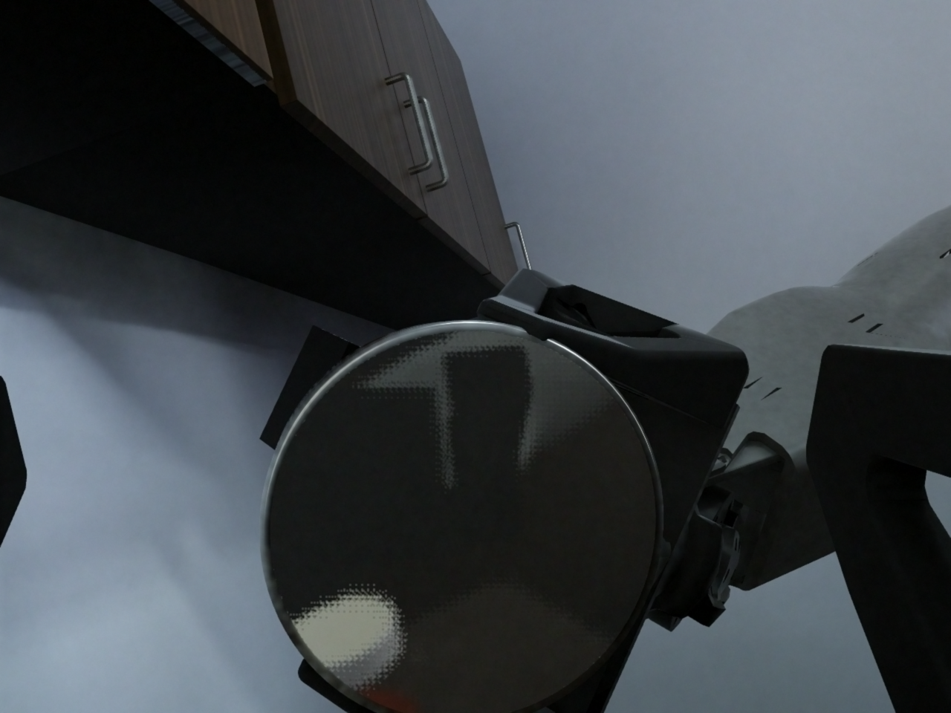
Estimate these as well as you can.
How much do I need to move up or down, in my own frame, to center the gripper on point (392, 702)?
Down: 80 mm.
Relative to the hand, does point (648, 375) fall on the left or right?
Right.
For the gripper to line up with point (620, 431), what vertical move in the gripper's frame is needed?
Down: 37 mm.
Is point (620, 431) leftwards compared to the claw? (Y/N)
N.
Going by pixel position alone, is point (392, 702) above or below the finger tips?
Below.
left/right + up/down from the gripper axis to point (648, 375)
Right: 44 mm, down: 37 mm.
